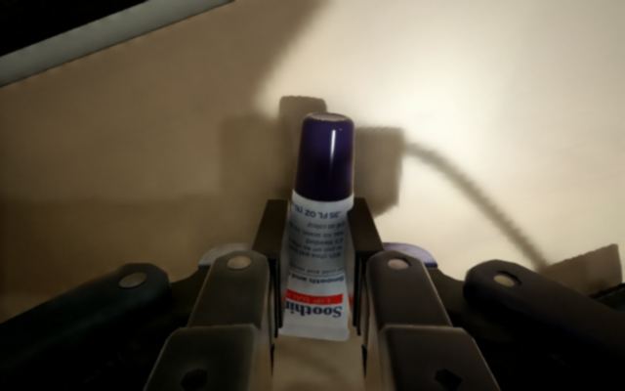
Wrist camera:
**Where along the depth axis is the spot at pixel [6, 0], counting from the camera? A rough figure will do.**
50 cm

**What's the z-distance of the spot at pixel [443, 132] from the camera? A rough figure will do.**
11 cm

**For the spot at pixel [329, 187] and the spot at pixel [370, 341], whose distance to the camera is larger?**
the spot at pixel [329, 187]

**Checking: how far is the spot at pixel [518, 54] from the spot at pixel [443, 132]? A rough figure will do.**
3 cm

